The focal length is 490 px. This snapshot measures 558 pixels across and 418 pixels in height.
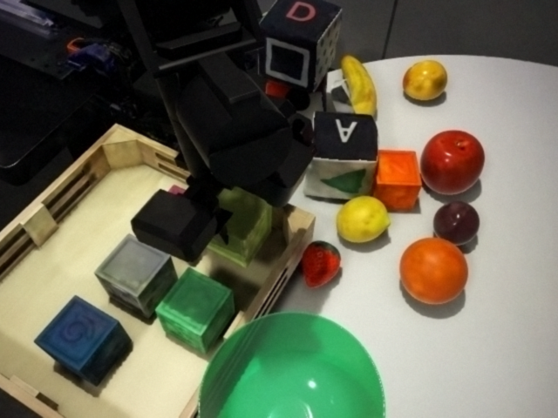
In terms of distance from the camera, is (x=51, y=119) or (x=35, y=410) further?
(x=51, y=119)

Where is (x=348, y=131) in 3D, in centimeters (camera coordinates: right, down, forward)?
(8.2, -9.2, 57.4)

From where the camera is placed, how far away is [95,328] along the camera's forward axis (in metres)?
0.460

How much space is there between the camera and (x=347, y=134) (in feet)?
1.872

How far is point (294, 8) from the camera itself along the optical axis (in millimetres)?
581

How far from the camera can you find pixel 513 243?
23.19 inches

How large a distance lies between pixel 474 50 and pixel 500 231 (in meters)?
1.162

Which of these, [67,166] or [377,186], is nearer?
[377,186]

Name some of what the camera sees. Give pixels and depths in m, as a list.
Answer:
- dark purple fruit (459, 218): 0.549 m
- red round fruit (454, 160): 0.573 m
- orange fruit (440, 280): 0.491 m
- green block (184, 316): 0.468 m
- blue block (91, 338): 0.454 m
- banana (363, 92): 0.680 m

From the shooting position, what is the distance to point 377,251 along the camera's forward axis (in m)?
0.579

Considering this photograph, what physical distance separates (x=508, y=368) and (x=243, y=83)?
41.4 cm

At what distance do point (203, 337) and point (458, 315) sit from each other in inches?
10.93

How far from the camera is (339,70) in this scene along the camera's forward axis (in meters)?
0.764

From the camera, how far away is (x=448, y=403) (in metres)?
0.481

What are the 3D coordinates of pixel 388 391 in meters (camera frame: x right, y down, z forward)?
(0.110, 0.183, 0.487)

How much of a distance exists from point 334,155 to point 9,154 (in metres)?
0.401

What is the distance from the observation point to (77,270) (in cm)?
55.1

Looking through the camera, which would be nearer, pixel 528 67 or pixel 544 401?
pixel 544 401
